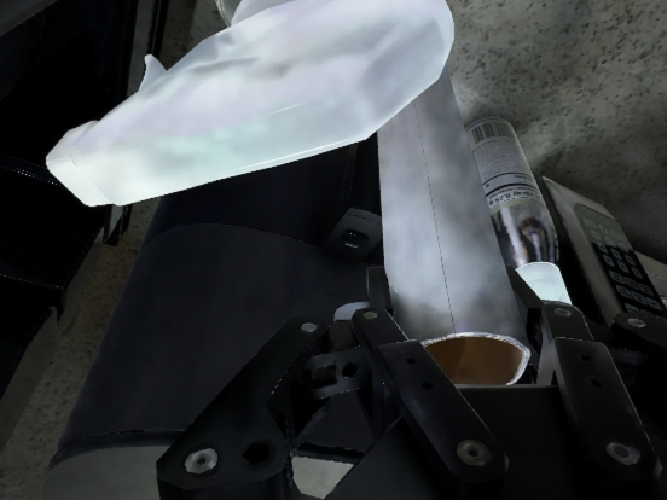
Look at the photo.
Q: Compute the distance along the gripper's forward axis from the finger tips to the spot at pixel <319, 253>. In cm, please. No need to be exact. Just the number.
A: 11
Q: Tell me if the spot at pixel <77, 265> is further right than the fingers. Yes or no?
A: No.
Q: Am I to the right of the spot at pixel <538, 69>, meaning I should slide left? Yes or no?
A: No.
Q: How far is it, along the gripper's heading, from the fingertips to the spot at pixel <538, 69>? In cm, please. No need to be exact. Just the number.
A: 23
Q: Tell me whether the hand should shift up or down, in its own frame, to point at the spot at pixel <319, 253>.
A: down
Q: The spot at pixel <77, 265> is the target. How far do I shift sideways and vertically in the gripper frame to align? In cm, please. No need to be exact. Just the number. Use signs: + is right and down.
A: -28, 6
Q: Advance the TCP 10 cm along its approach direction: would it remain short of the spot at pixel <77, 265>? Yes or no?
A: Yes.
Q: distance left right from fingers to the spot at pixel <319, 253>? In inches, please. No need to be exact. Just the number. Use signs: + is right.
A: -2
